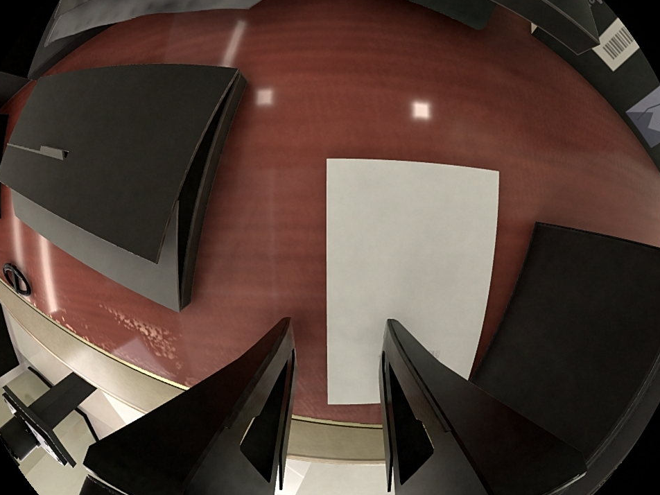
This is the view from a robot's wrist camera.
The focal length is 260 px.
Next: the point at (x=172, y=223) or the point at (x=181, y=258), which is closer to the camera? point at (x=172, y=223)
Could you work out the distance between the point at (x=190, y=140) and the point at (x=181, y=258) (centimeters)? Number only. 5.0
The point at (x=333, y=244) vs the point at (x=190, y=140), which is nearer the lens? point at (x=190, y=140)
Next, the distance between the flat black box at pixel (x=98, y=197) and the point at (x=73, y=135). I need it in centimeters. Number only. 4.2
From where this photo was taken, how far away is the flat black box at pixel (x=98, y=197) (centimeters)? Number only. 6.8
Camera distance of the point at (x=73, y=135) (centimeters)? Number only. 6.9
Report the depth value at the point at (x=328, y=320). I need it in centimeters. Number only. 10.1
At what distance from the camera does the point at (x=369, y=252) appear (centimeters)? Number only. 9.6
